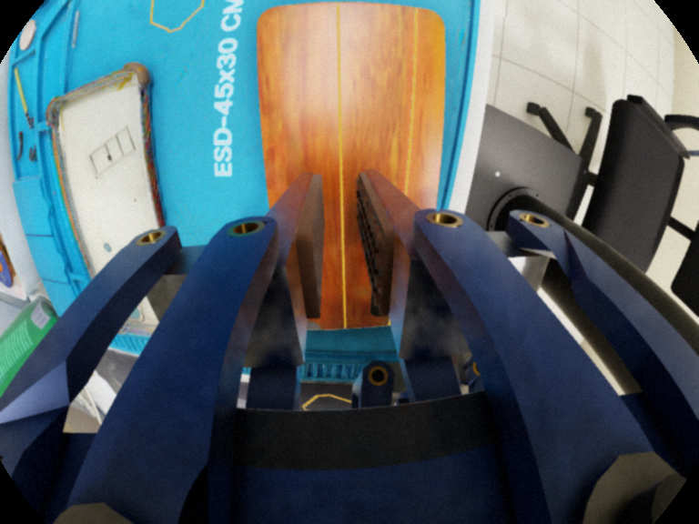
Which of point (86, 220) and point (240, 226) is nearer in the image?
point (240, 226)

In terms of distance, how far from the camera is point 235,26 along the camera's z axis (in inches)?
3.26

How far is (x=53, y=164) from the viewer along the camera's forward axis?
8.7 centimetres

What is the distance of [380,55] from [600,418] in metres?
0.119

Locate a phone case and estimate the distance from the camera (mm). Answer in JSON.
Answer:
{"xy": [90, 207], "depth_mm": 112}

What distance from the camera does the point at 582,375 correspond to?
0.015m

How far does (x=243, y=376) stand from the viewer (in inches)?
7.73

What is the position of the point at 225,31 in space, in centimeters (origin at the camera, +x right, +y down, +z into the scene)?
(-5.5, -10.2, 8.3)

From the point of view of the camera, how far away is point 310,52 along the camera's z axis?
8.5 cm

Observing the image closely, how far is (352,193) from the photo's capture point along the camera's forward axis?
4.60 inches

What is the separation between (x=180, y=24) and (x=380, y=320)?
190mm

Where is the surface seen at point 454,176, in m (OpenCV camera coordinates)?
(0.050, -0.041, 0.121)

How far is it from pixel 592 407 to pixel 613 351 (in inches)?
17.77

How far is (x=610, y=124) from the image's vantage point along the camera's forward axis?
0.433m

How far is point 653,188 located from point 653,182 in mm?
27

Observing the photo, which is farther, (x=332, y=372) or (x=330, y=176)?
(x=332, y=372)

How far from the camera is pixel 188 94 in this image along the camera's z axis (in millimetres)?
96

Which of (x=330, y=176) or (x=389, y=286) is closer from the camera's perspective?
(x=389, y=286)
